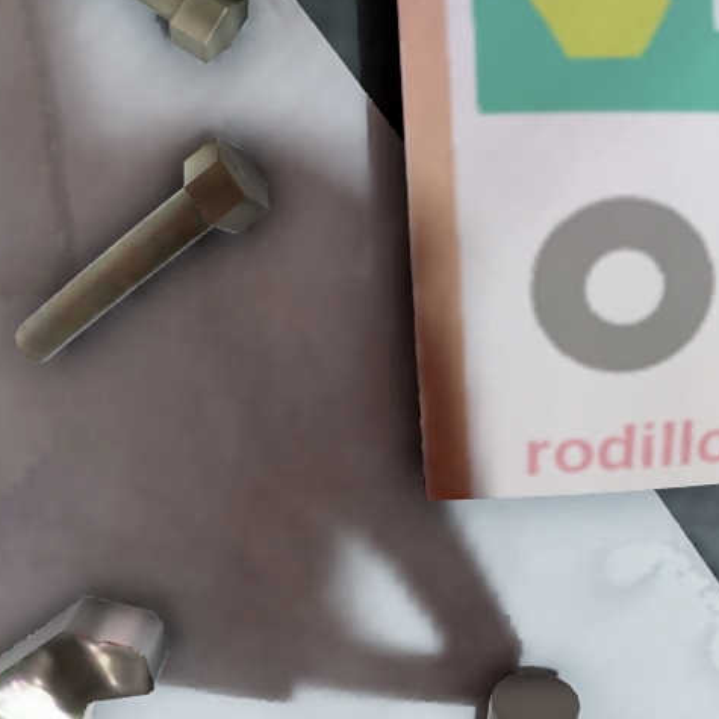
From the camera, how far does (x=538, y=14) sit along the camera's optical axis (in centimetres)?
7.1

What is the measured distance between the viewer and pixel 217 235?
90mm

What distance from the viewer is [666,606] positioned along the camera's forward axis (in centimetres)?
10.4

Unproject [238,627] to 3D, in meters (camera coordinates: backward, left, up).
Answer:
(-0.112, 0.018, -0.039)

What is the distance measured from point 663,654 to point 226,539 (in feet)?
0.216

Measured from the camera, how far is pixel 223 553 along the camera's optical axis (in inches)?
4.20

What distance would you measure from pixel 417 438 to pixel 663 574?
0.040 metres

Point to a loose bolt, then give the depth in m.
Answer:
[199, 12], 0.074 m

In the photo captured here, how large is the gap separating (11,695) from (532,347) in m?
0.096

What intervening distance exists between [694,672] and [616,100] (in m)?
0.087

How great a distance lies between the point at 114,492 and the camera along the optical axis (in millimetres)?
105

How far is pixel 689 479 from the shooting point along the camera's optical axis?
88mm

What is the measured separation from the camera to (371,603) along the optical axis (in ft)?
0.353

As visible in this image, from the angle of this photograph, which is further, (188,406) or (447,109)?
(188,406)

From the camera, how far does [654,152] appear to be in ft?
0.245

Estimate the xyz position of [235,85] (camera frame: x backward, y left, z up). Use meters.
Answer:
(-0.084, 0.014, 0.030)

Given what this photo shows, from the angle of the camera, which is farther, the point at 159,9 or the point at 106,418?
the point at 106,418
